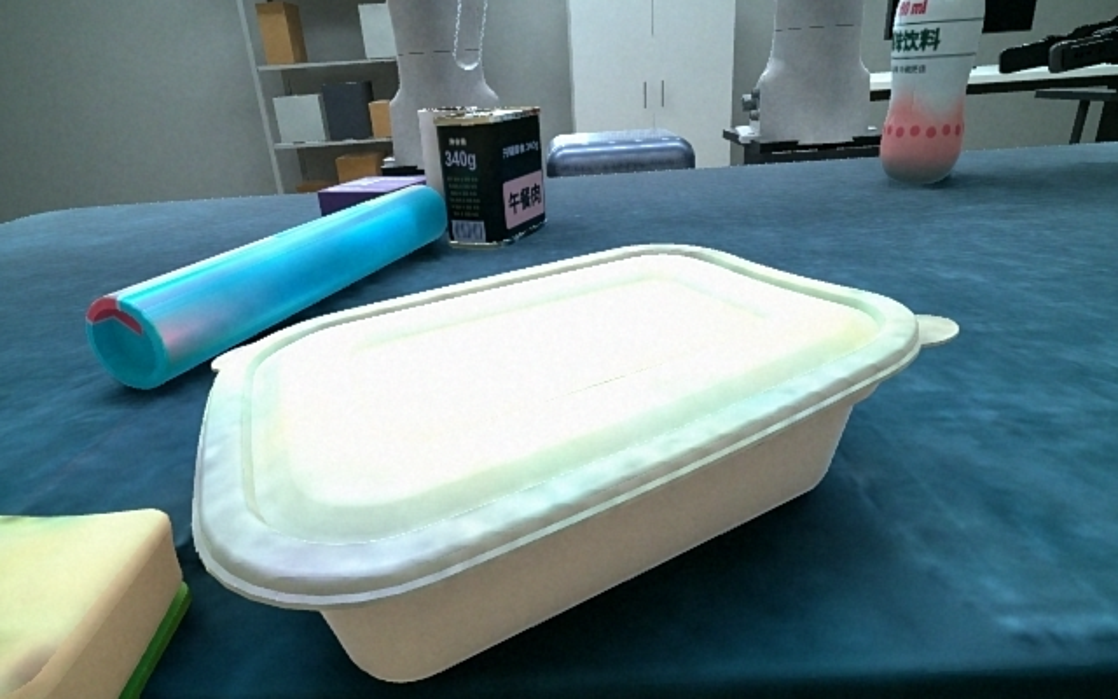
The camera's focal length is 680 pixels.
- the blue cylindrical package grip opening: 4.5 cm
